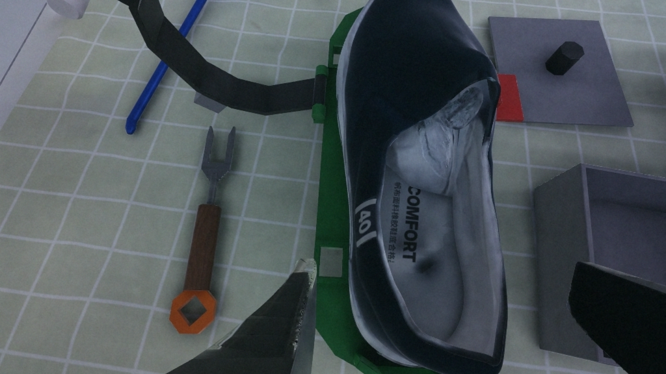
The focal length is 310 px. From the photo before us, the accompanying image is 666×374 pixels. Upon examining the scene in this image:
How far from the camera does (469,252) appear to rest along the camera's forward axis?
165 millimetres

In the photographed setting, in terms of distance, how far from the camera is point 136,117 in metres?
0.275

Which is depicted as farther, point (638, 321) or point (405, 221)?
point (405, 221)

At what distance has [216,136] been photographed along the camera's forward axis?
0.909 feet

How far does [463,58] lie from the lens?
143 millimetres

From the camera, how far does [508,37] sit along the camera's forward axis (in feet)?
1.007

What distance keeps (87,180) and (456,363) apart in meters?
0.301

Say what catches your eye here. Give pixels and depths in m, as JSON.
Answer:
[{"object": "navy canvas shoe", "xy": [410, 81], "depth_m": 0.161}, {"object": "box lid", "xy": [551, 78], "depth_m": 0.290}, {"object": "fork", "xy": [201, 245], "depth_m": 0.225}]

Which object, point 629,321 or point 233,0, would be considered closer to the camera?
point 629,321

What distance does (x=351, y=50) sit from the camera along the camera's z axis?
0.710 ft

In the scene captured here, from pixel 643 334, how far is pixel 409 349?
0.070m

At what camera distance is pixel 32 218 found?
24.9cm

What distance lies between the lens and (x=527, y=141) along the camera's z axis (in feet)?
0.909

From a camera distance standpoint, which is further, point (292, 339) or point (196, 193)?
point (196, 193)

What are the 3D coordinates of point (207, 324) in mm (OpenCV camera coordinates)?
(-87, 96, 214)

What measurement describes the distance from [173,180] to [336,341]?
186 millimetres

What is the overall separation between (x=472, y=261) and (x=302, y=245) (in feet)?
0.415

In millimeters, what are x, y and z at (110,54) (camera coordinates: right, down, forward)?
(-221, -133, 308)
